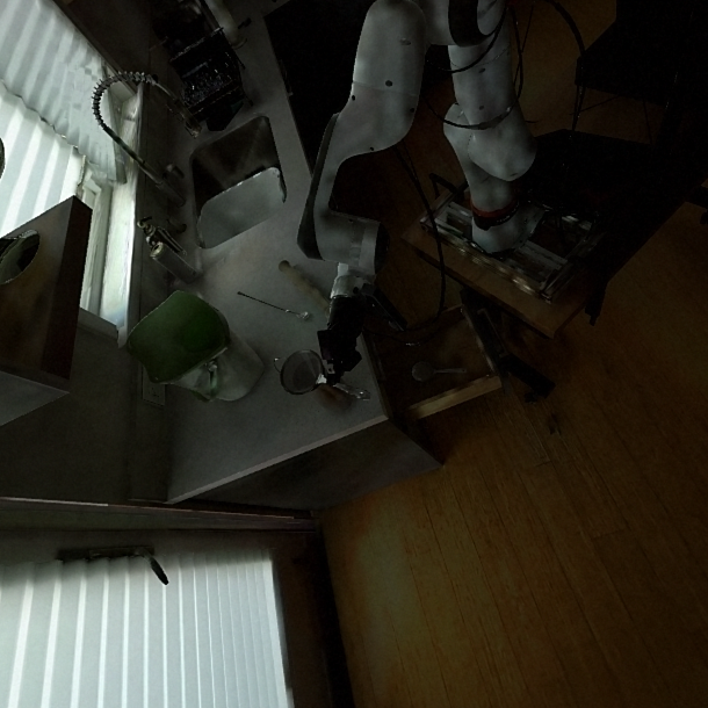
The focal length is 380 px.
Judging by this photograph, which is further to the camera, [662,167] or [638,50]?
[638,50]

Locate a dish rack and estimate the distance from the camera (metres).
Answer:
[209, 66], 1.872 metres

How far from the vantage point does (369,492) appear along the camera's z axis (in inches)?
68.71

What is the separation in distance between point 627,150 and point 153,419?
144.1 cm

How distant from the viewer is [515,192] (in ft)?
3.227

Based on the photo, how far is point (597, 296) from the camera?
1.030 m

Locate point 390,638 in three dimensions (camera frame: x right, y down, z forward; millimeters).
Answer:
(147, 1112, 1491)

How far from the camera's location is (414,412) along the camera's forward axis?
3.727 ft

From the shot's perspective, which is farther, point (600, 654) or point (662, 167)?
point (600, 654)

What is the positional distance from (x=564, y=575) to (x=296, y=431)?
1.162 metres

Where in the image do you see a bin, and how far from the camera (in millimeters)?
(194,359), 883 millimeters

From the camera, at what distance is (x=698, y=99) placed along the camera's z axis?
104.4cm

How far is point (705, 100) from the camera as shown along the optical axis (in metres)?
1.033

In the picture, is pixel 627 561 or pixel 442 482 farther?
pixel 442 482

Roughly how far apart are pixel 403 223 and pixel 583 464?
162.0 cm

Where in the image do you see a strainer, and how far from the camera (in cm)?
(295, 373), 83.2 cm

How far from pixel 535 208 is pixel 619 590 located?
1.314 m

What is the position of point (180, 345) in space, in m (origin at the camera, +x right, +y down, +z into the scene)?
(-0.404, -0.020, 0.923)

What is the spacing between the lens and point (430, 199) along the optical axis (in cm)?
232.8

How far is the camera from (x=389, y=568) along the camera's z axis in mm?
1593
